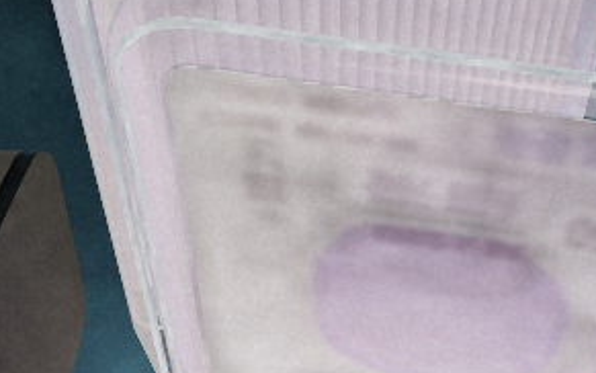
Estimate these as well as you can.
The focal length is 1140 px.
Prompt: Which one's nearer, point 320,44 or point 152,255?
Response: point 320,44

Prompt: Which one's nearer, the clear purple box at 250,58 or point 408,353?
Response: the clear purple box at 250,58

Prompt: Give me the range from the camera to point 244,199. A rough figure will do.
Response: 0.10 meters

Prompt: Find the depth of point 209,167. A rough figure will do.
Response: 0.10 meters

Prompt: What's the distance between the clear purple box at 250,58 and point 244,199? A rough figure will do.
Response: 0.02 meters

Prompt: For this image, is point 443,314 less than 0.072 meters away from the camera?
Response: nope

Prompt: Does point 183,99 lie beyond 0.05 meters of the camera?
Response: yep

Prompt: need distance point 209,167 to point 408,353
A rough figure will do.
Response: 0.03 meters

